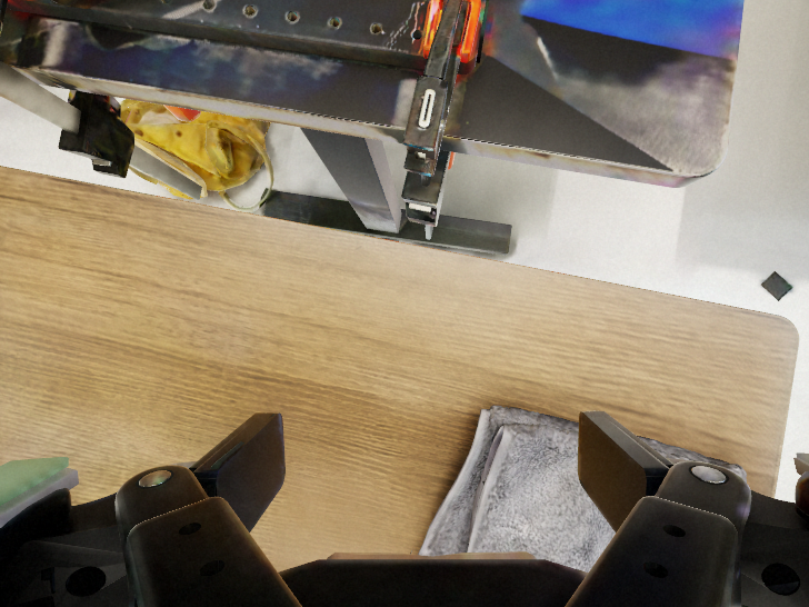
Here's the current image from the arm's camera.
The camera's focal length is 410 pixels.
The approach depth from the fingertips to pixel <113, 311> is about six inches.
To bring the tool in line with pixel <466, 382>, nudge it right.
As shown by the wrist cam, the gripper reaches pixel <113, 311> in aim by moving up.
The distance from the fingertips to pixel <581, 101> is nine inches.
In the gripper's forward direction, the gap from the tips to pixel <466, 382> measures six inches.
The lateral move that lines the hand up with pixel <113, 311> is nine inches to the left.
